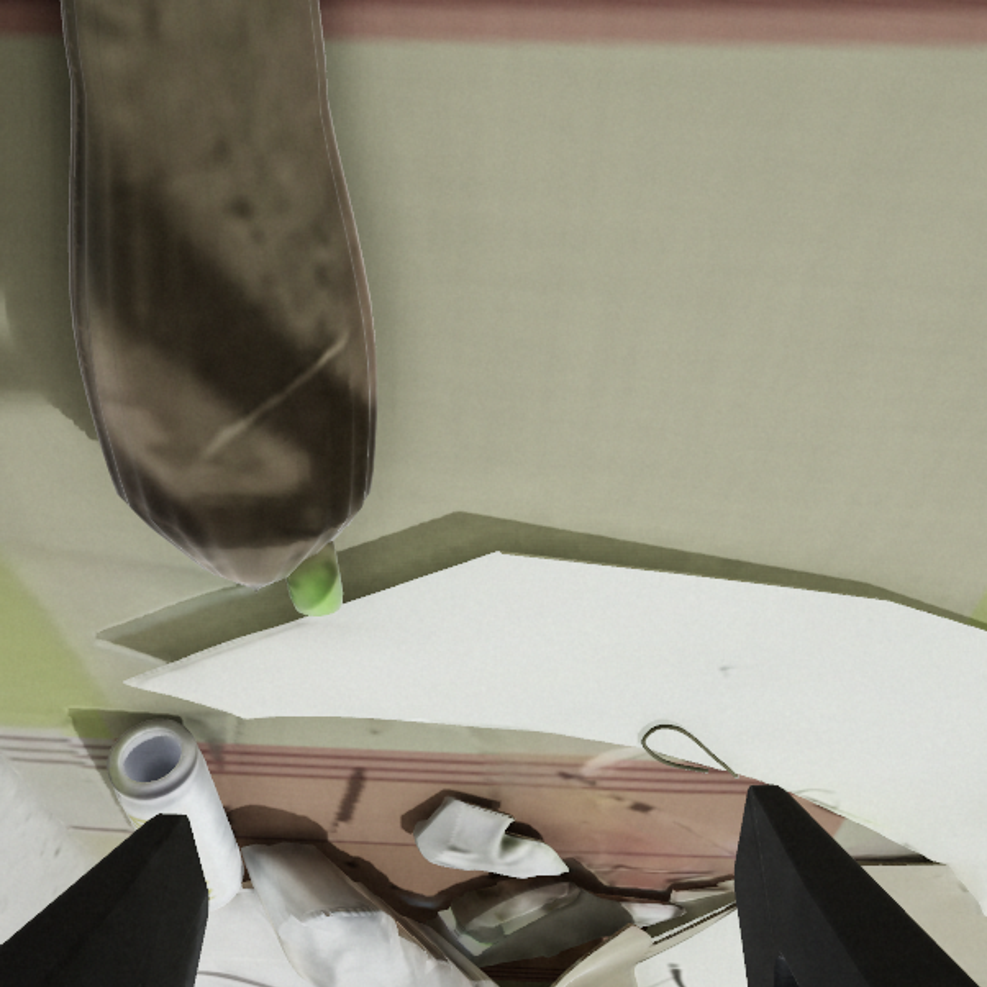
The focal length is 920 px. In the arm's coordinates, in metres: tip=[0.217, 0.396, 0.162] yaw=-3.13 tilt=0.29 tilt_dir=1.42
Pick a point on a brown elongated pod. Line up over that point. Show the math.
Brown elongated pod: pixel (254, 182)
Going straight down, the gripper lands at: (507, 419)
Offset right in the image ~ -0.023 m
Offset up in the image ~ 0.045 m
Image right, in the arm's axes = (cos(yaw), sin(yaw)) = (cos(-3.13), sin(-3.13)) = (-1.000, -0.012)
Image up, in the arm's axes = (-sin(yaw), cos(yaw)) = (0.012, -1.000)
Move = offset right * image right + offset up * image up = -0.023 * (-1.000, -0.012) + 0.045 * (0.012, -1.000) = (0.024, -0.045) m
Goal = tip + move = (0.217, 0.396) + (0.024, -0.045) = (0.241, 0.351) m
Distance to move = sqrt(0.024**2 + (-0.045)**2) = 0.051 m
Lined up before moving (within 0.02 m)? 0.051 >= 0.02, so no
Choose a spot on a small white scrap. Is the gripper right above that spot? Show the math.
Small white scrap: pixel (454, 828)
Going straight down, the gripper lands at: (507, 419)
Offset right in the image ~ -0.015 m
Offset up in the image ~ -0.126 m
Image right, in the arm's axes = (cos(yaw), sin(yaw)) = (cos(-3.13), sin(-3.13)) = (-1.000, -0.012)
Image up, in the arm's axes = (-sin(yaw), cos(yaw)) = (0.012, -1.000)
Move = offset right * image right + offset up * image up = -0.015 * (-1.000, -0.012) + (-0.126) * (0.012, -1.000) = (0.013, 0.126) m
Goal = tip + move = (0.217, 0.396) + (0.013, 0.126) = (0.230, 0.522) m
Distance to move = sqrt(0.013**2 + 0.126**2) = 0.127 m
Lined up (within 0.02 m)? 0.127 >= 0.02, so no
